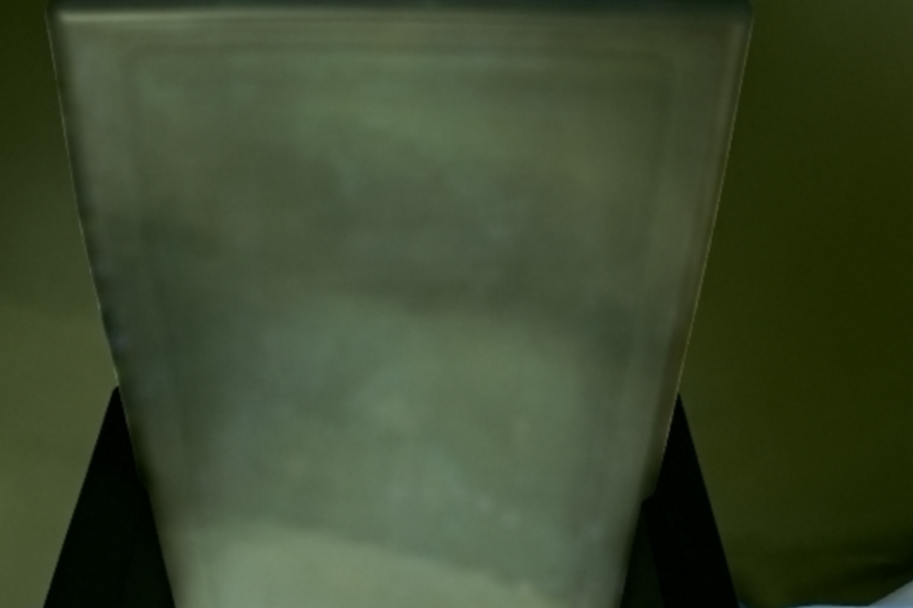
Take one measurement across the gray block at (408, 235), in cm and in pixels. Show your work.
Real size: about 5.0 cm
Edges: (82, 235), (711, 235)
Size in the image = 711 - 82 = 629 px
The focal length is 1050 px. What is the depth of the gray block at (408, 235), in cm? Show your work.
Distance = focal length * real size / size in the image = 1050 * 5.0 / 629 = 8.3 cm
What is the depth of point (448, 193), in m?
0.082
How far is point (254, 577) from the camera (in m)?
0.112
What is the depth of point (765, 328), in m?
0.203
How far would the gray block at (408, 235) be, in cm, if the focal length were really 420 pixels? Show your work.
Distance = focal length * real size / size in the image = 420 * 5.0 / 629 = 3.3 cm
